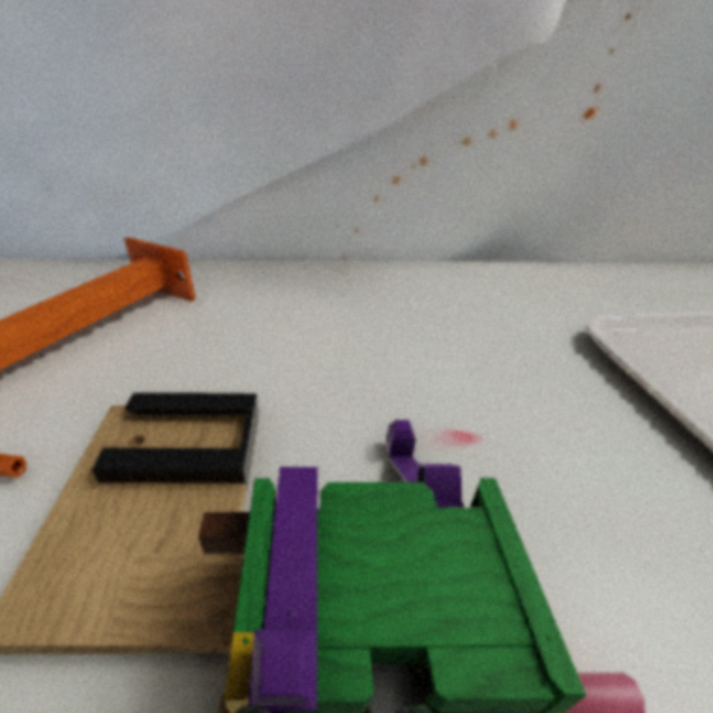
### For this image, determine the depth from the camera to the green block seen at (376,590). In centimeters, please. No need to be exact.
11 centimeters

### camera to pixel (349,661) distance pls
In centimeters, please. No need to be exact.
9 centimeters

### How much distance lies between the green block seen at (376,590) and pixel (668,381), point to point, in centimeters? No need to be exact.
30 centimeters

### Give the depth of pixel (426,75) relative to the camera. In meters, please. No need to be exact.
0.38 meters

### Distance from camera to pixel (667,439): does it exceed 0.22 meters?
Yes

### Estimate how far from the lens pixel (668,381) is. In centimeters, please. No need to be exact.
32 centimeters

